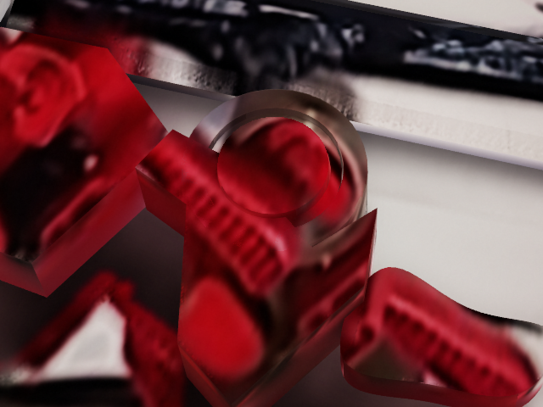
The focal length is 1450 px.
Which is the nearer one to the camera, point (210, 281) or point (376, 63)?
point (210, 281)

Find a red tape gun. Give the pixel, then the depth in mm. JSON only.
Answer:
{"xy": [294, 292], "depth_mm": 748}

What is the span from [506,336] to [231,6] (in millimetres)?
256

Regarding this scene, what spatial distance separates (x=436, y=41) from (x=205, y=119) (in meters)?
0.144

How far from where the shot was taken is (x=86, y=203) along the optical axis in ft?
2.573

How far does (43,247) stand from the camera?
2.536ft

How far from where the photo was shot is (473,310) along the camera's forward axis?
2.493ft

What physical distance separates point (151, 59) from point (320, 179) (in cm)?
13.9

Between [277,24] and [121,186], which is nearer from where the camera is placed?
[121,186]

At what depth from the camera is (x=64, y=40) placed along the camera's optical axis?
835mm

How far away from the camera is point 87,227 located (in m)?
0.793

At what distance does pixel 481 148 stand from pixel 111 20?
0.229 metres

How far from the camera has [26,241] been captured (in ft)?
2.543

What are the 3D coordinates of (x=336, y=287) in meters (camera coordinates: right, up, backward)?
(0.033, -0.044, -0.748)

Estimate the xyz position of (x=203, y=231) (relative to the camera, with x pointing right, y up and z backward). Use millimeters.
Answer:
(-36, -15, -767)

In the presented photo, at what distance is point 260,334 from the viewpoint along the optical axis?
0.738m

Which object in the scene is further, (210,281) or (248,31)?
(248,31)

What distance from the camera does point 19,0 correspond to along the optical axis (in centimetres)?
86.3
